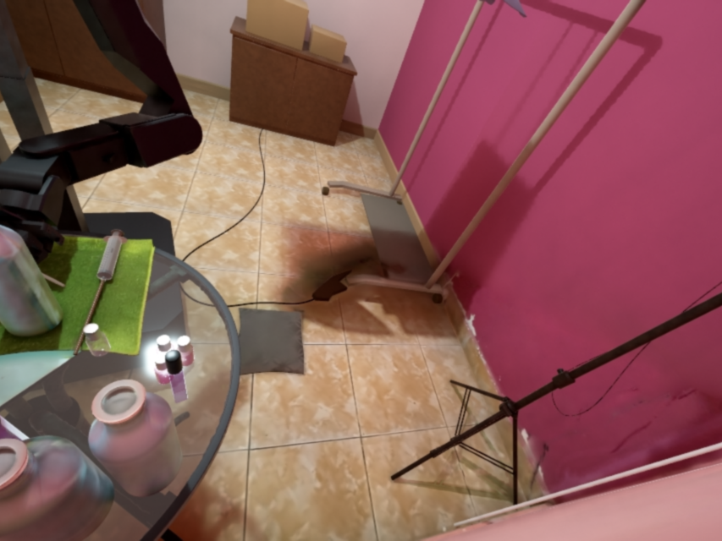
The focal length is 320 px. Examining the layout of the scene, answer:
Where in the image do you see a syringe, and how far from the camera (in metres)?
[107,267], 0.580 metres

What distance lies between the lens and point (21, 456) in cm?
24.7

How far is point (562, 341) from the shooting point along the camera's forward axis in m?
1.211

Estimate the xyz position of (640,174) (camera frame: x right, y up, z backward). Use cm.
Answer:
(91.6, 31.5, -101.3)

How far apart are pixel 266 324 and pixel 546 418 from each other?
123.1 centimetres

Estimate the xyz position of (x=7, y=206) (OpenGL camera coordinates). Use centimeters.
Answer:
(-53.9, 9.8, -49.8)

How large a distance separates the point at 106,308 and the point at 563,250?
56.18 inches

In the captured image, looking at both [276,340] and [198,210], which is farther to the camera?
[198,210]

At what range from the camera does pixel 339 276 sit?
177.2cm

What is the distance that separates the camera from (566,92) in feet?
3.658

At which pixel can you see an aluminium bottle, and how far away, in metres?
[12, 271], 0.409 metres

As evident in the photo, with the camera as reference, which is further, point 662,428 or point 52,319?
point 662,428

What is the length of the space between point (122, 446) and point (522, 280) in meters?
1.473

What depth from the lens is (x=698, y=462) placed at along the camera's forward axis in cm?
82.3

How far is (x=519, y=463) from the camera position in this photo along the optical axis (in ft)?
4.361

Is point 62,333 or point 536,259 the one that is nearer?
point 62,333

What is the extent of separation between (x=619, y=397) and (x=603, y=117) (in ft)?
3.247

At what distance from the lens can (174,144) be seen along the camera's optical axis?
72.0cm

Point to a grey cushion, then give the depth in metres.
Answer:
(269, 348), 1.360 metres

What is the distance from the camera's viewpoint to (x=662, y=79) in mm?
980
